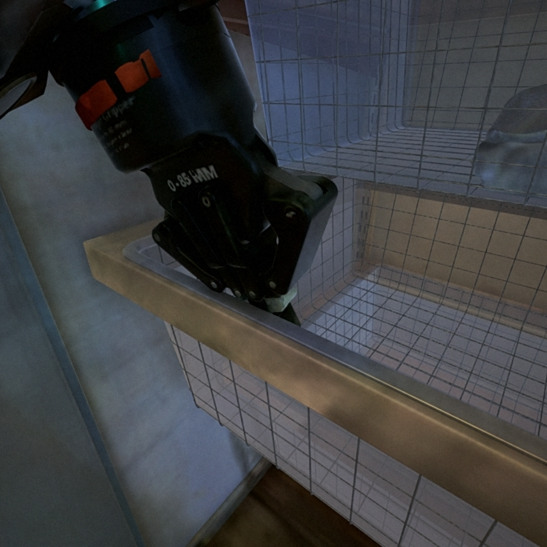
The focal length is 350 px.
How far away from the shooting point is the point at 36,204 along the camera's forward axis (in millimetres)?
299

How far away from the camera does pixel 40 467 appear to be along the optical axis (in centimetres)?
32.2

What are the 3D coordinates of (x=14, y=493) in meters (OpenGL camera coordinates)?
(-0.231, -0.195, -0.310)

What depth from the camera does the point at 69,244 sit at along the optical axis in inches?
12.99

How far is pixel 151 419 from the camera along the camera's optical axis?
0.48m

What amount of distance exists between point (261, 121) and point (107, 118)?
38.1 cm

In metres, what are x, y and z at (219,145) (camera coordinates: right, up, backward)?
(-0.022, 0.054, -0.146)

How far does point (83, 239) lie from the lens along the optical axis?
339 millimetres

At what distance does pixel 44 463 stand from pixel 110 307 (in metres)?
0.15

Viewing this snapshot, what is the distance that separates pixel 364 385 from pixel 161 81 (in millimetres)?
146

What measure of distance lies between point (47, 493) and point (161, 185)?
1.105 feet

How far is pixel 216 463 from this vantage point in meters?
0.65

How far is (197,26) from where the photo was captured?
0.432 feet

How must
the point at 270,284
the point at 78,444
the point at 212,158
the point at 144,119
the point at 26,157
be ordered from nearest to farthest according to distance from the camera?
the point at 144,119, the point at 212,158, the point at 270,284, the point at 26,157, the point at 78,444

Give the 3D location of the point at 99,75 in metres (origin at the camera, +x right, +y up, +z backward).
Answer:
(-0.064, 0.073, -0.128)

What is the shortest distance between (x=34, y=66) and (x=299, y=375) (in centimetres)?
17.4

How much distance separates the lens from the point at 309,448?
0.24m

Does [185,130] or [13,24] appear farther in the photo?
[185,130]

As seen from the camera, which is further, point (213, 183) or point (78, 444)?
point (78, 444)

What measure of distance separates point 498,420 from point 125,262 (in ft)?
0.78

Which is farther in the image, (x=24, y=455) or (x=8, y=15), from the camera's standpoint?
(x=24, y=455)

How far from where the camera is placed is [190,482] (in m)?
0.60

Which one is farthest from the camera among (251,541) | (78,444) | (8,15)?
(251,541)
